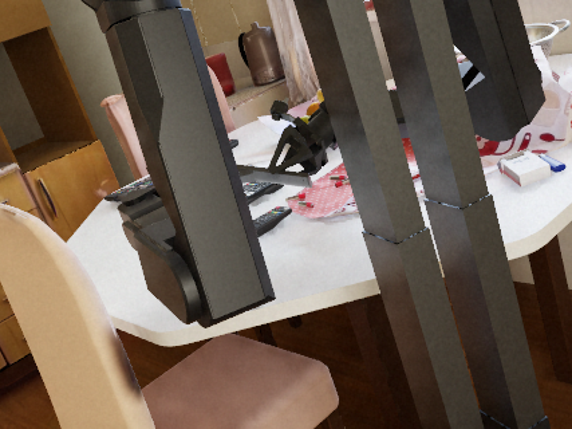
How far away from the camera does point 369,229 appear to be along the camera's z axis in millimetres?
847

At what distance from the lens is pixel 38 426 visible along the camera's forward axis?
258.2 centimetres

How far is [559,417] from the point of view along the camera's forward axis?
1.79 metres

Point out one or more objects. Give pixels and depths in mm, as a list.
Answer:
- small carton (521, 174): 1202 mm
- pink covered chair (58, 341): 1311 mm

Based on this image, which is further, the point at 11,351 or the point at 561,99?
the point at 11,351

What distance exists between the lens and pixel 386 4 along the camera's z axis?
0.79 m

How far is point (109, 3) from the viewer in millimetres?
742

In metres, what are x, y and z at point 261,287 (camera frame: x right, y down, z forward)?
(-0.026, 0.080, 0.791)

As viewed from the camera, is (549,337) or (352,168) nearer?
(352,168)

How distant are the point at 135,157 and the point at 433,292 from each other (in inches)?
60.04

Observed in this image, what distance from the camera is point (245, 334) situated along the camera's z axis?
2.73 metres

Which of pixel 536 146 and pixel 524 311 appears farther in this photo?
pixel 524 311

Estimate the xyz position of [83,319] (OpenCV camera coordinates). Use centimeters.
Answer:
(-32.3, 16.8, 115.4)

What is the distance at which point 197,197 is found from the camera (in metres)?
0.76

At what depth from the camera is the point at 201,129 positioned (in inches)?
29.70

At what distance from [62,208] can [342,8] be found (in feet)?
7.73

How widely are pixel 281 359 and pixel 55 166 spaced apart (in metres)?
1.65

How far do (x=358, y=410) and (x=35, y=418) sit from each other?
1.27 meters
